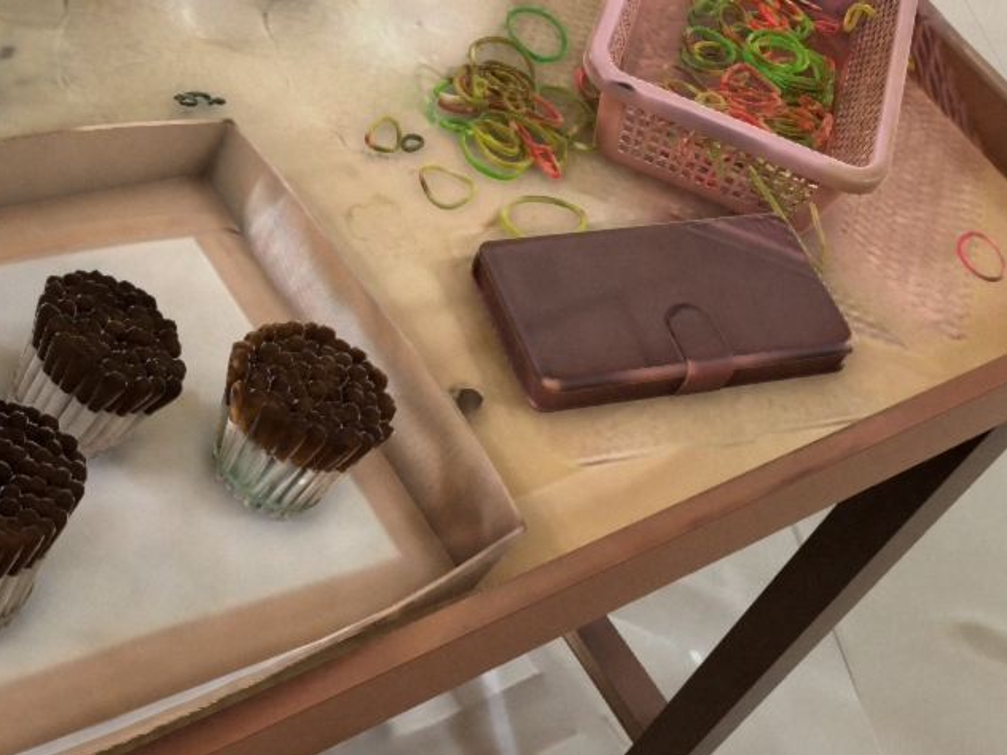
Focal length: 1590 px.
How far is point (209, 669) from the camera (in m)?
0.595
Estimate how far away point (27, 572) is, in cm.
55.0
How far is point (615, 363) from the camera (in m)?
0.729
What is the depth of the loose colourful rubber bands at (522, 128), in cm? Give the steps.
Physical size ~ 7.6 cm
Edges: (456, 70), (563, 164)
Size in the image = sqrt((563 - 456)**2 + (164 - 70)**2) = 142 px
Distance from the camera = focal length * physical size / size in the image = 1590 * 7.6 / 142 = 85.1 cm
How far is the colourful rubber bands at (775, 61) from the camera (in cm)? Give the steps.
Physical size ~ 8.7 cm
Edges: (690, 26), (833, 85)
Size in the image = sqrt((833 - 690)**2 + (85 - 26)**2) = 155 px
Distance from the camera = focal length * physical size / size in the image = 1590 * 8.7 / 155 = 89.2 cm
